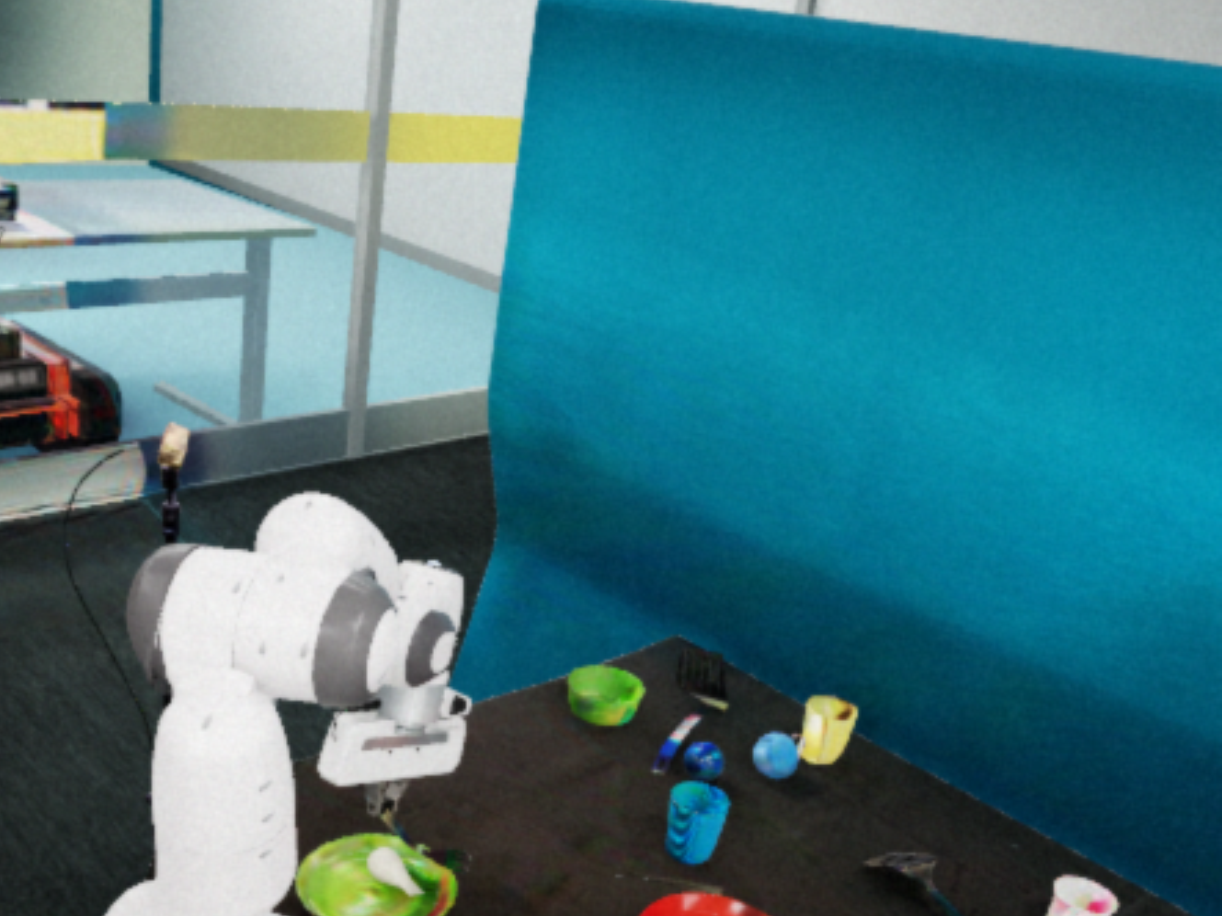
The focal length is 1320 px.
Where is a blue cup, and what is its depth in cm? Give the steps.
Position in the image: (702, 815)
Edges: (693, 862), (702, 784)
Span in the image = √((702 - 693)² + (862 - 784)²) = 79 px
True span ≈ 10.0 cm
Depth = focal length × true span / span in the image = 1320 × 10.0 / 79 = 167.1 cm
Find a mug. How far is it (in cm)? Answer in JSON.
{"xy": [1079, 898], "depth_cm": 164.8}
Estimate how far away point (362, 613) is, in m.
1.004
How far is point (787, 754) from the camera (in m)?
1.883
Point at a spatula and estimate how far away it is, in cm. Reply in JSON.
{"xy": [699, 693], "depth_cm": 210.8}
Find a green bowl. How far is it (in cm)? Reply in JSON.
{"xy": [599, 693], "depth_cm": 205.9}
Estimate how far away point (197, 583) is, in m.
1.021
